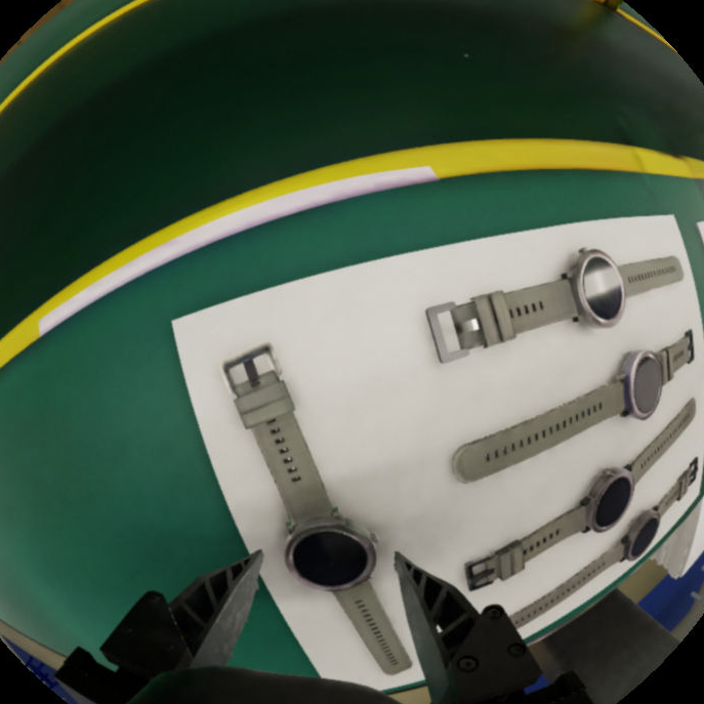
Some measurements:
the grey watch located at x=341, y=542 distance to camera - 12.9 cm.
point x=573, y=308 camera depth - 13.9 cm.
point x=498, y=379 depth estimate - 14.6 cm.
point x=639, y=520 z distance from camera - 14.3 cm.
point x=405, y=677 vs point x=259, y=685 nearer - Point x=259, y=685.
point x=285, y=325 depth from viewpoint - 14.2 cm.
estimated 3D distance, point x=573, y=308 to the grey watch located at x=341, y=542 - 17.2 cm.
